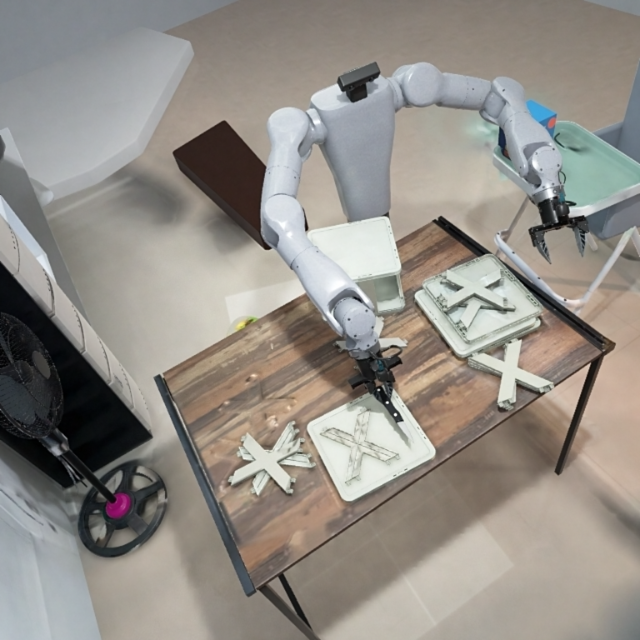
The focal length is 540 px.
### Distance from the black handled knife at [400, 419] to the spot at [247, 468]?
A: 0.40 meters B: 0.27 meters
A

### which is deeper the spot at [376, 282] or the pale panel at [388, 437]
A: the spot at [376, 282] B: the pale panel at [388, 437]
A

### What depth would a depth sensor at the camera report for the black handled knife at [400, 419]?
A: 1.34 meters B: 0.68 meters
A

### Check whether the distance from the camera to the spot at [460, 314] is below 0.9 meters.
A: Yes B: No
B

